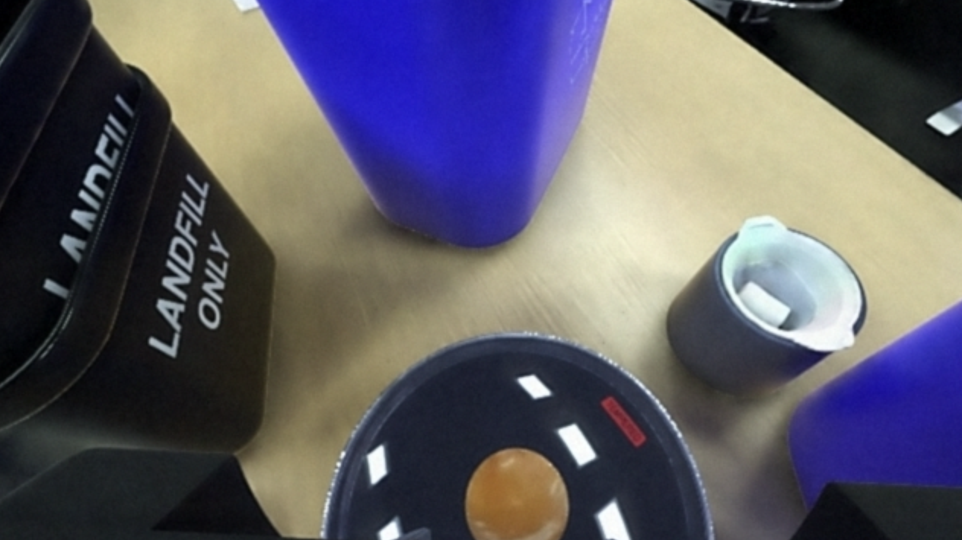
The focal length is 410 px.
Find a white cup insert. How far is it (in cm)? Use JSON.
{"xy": [805, 270], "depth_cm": 26.3}
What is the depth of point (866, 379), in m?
0.210
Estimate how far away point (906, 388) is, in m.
0.181
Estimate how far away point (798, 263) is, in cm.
26.5
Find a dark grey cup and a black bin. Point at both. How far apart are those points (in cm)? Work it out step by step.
Dark grey cup: pixel (697, 327), depth ≈ 27.0 cm
Black bin: pixel (156, 378), depth ≈ 18.2 cm
Offset across the image ≈ 28.0 cm
Depth offset = 27.0 - 18.2 = 8.8 cm
Total distance = sqrt(offset across the image^2 + depth offset^2) = sqrt(28.0^2 + 8.8^2) = 29.4 cm
